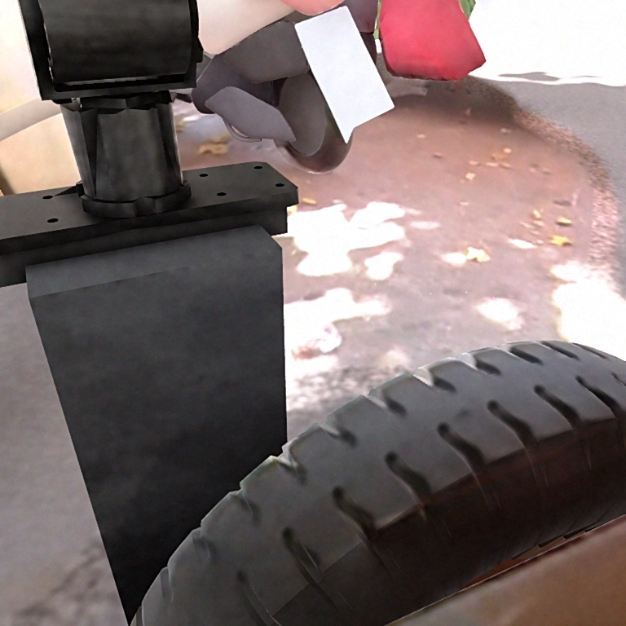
- the spot at (77, 207) depth estimate: 34 centimetres
- the spot at (81, 44) depth estimate: 26 centimetres
- the spot at (455, 448) depth estimate: 28 centimetres
- the spot at (37, 117) depth estimate: 70 centimetres
